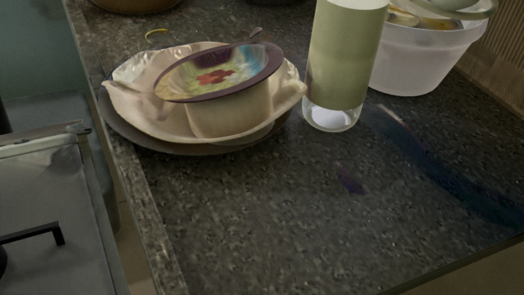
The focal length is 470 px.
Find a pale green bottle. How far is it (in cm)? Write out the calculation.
Pixel: (339, 53)
Opposite edges: (308, 57), (373, 68)
Size in the image = sqrt((373 - 308)^2 + (68 - 57)^2) = 66 px
True size: about 7.8 cm
Distance = focal length * true size / size in the image = 470 * 7.8 / 66 = 55.5 cm
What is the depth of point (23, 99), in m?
1.62
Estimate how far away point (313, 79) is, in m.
0.58
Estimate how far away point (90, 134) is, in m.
1.51
